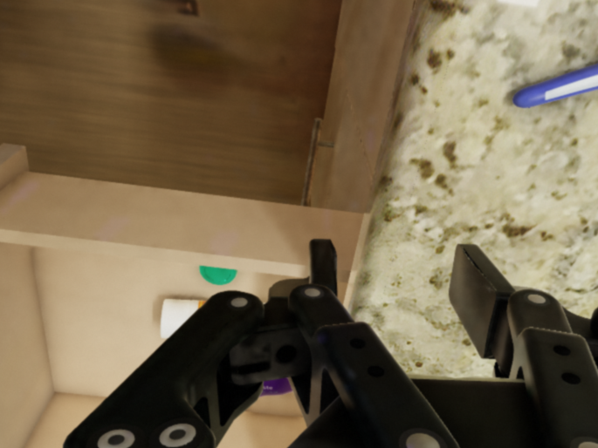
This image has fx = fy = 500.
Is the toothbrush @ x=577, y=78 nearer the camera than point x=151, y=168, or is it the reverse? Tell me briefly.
The toothbrush @ x=577, y=78.
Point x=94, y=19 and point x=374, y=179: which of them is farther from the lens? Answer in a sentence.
That's point x=94, y=19.
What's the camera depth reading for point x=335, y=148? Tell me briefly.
About 0.705 m from the camera.
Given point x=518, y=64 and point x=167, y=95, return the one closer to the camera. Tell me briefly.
Looks like point x=518, y=64.
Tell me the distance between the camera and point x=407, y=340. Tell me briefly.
Approximately 0.270 m.
